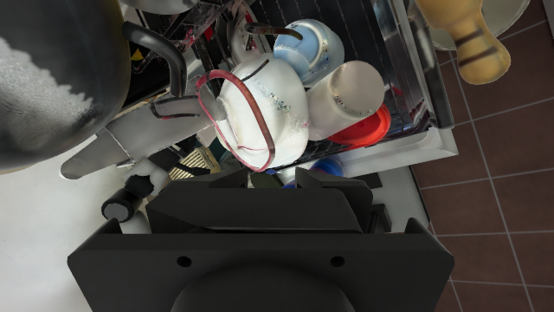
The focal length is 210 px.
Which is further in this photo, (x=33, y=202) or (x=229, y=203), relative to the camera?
(x=33, y=202)

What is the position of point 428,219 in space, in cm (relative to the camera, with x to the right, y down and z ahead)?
(81.2, 34.2, 112.9)

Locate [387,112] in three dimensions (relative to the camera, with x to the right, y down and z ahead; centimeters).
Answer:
(12.3, -4.9, 23.4)

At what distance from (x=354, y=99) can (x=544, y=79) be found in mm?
1231

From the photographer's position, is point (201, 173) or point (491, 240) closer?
point (201, 173)

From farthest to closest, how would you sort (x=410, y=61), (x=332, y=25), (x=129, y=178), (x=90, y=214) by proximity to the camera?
(x=90, y=214), (x=129, y=178), (x=332, y=25), (x=410, y=61)

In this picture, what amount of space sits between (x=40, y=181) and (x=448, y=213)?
167.6 cm

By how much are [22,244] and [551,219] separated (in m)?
1.89

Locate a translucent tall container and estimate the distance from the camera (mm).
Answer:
[366, 87], 200 mm

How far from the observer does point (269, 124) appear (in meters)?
0.24

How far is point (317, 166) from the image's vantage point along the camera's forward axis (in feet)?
1.38

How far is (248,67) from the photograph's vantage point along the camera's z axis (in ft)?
0.84

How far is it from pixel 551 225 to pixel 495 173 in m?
0.32

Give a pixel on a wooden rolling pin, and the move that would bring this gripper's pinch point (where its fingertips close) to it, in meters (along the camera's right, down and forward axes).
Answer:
(485, 55), offset (0.172, -0.095, 0.009)

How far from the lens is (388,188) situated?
109.8 cm

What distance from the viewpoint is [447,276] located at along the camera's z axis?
5.7 cm

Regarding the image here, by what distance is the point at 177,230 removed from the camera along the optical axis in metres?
0.07

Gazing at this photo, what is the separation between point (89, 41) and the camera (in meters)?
0.11

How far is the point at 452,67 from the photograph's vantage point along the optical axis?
3.214 ft
